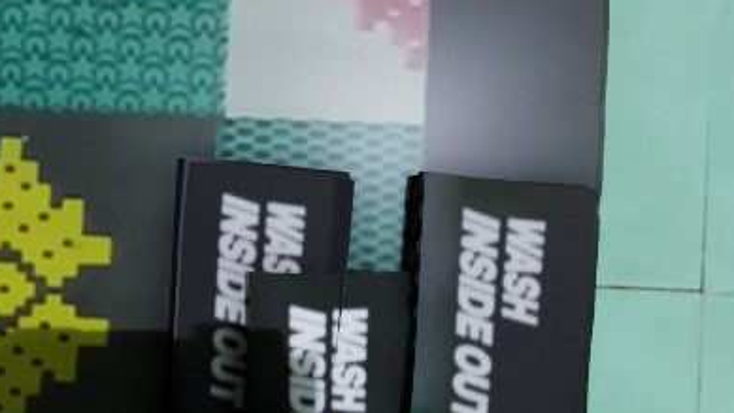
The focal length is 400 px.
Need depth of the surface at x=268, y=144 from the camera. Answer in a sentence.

That's 10.3 centimetres.

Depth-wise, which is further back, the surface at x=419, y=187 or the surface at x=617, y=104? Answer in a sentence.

It would be the surface at x=617, y=104.

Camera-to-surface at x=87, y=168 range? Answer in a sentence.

It's 9.3 centimetres away.

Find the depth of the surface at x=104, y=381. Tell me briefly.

9.8 centimetres, roughly.

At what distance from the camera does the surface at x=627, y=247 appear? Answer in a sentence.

It's about 42.6 centimetres away.

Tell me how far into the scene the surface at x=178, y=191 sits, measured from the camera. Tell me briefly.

Looks like 9.6 centimetres.

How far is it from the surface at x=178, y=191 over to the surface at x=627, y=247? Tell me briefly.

About 42.6 centimetres, straight-line.

